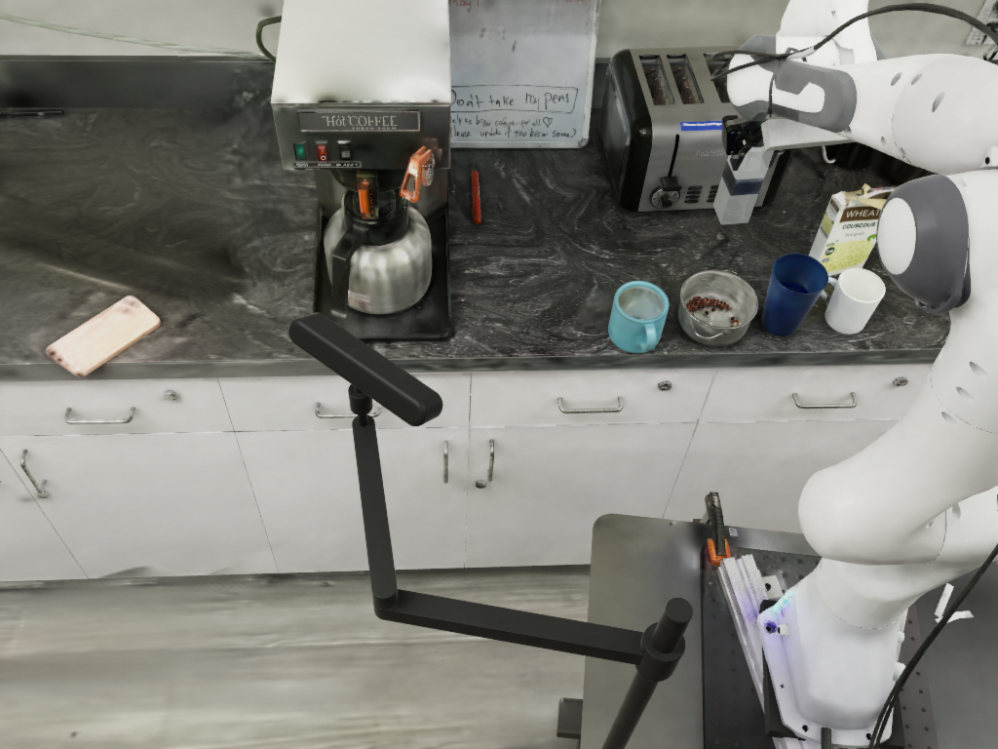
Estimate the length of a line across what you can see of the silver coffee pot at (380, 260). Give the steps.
Real size ≈ 16.0 cm
Edge pixels: (325, 254), (431, 248)
Apparent size = √((431 - 325)² + (254 - 248)²) = 106 px
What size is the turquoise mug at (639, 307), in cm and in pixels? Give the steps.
Real size ≈ 11.0 cm
Edge pixels: (629, 352), (646, 282)
Apparent size = √((646 - 629)² + (352 - 282)²) = 72 px
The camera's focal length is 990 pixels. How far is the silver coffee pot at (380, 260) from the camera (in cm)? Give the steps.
Distance from the camera = focal length × real size / apparent size = 990 × 16.0 / 106 = 149.4 cm
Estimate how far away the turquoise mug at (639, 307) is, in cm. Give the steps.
Distance from the camera = focal length × real size / apparent size = 990 × 11.0 / 72 = 151.2 cm
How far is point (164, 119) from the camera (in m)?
1.816
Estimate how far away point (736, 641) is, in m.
1.377
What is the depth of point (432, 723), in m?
2.038
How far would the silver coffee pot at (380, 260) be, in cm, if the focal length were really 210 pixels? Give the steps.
Distance from the camera = focal length × real size / apparent size = 210 × 16.0 / 106 = 31.7 cm
